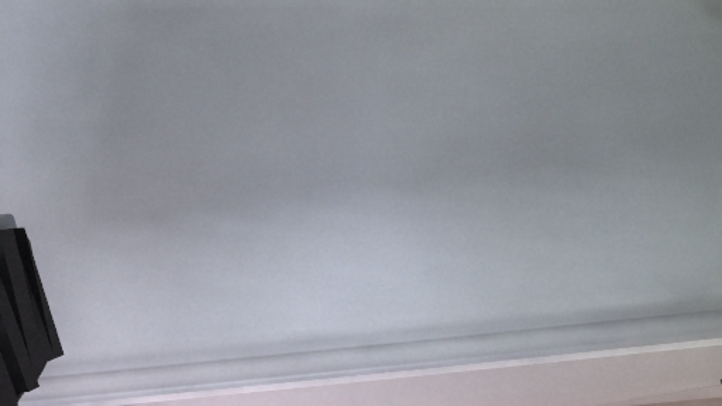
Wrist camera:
point (588,364) farther than point (51,329) by:
0.114 m
3D dist point (44,303) to point (51,329):
0.004 m
lens-to-point (13,374) distance:
0.079 m
